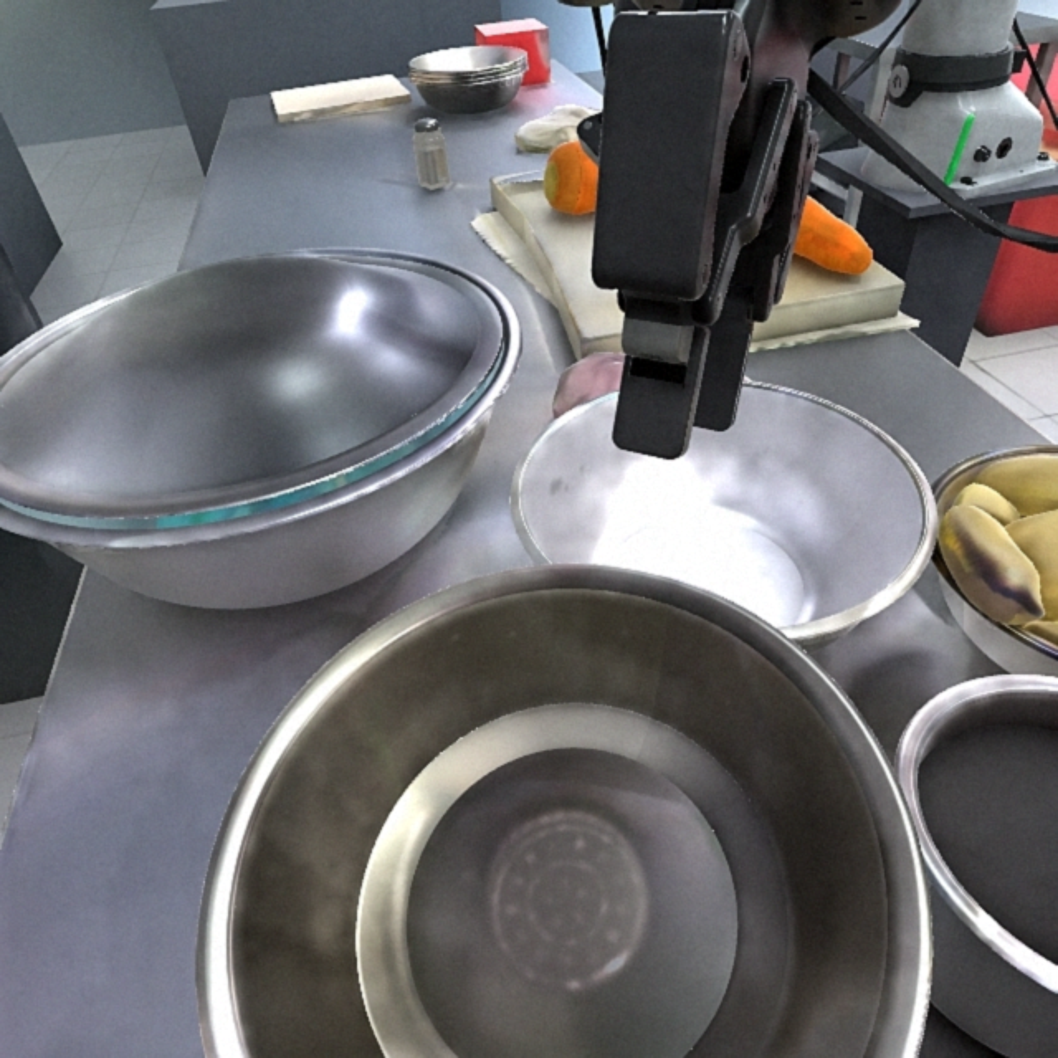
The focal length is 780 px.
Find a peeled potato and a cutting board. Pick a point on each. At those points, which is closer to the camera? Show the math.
Peeled potato: pixel (1000, 592), depth ≈ 34.5 cm
Cutting board: pixel (369, 88), depth ≈ 153.2 cm
Compare the depths: 34.5 < 153.2
Closer: peeled potato
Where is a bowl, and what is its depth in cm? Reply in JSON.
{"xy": [457, 61], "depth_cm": 145.4}
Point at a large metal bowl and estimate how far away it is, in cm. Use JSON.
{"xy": [88, 417], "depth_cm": 41.9}
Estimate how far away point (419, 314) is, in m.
0.491
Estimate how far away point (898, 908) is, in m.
0.231
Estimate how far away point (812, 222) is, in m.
0.715
